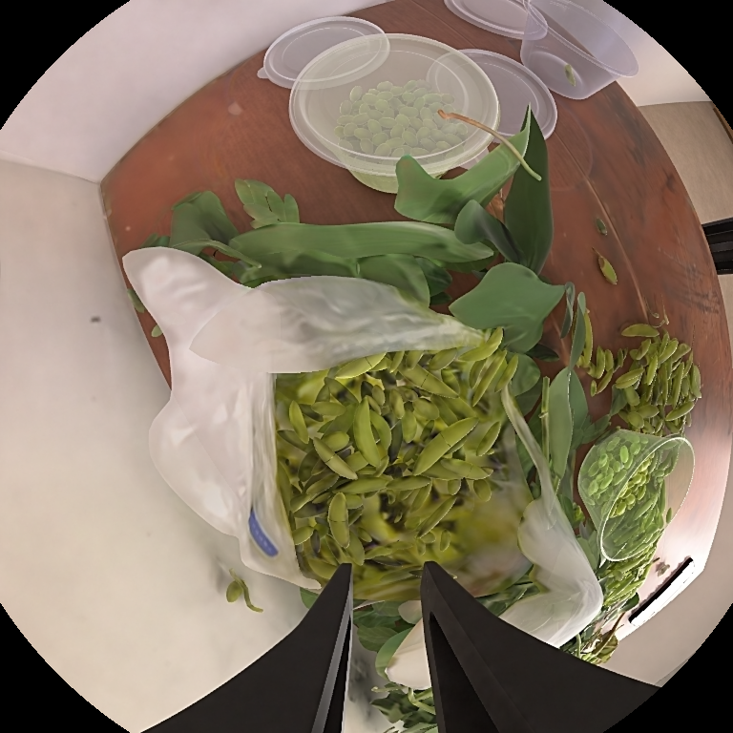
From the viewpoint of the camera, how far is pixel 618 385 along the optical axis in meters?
0.18

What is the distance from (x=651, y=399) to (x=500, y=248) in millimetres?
222

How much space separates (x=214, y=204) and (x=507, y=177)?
0.698 ft

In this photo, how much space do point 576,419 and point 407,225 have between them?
202mm

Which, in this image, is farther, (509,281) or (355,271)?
(355,271)

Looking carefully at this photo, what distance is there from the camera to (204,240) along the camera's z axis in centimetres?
16.4

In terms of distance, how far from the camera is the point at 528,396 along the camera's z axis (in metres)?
0.19

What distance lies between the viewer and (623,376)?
7.08 inches

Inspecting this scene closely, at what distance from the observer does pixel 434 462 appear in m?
0.17

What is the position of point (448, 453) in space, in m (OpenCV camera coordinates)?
(0.051, 0.055, 0.178)

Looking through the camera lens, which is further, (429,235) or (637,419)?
(637,419)

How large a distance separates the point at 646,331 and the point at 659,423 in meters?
0.08

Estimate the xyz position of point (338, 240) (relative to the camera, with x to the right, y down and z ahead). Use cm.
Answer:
(-1.6, -7.1, 16.0)

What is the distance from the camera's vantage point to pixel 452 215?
133mm

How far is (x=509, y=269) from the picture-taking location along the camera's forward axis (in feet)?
0.41

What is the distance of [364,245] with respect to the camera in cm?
15.5

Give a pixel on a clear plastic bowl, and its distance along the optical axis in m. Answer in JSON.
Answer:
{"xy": [620, 462], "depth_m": 0.158}

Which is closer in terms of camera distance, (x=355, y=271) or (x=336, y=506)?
(x=336, y=506)
